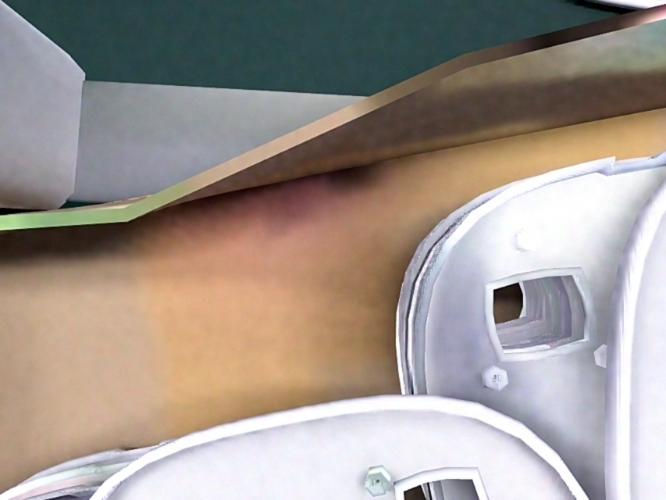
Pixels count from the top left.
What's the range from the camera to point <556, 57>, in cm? around 14.6 cm
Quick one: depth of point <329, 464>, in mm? around 137 mm
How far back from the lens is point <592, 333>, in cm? around 14.2 cm
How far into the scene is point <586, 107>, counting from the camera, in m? around 0.189 m
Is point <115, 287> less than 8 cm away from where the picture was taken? no
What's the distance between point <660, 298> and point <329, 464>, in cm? around 7.0 cm
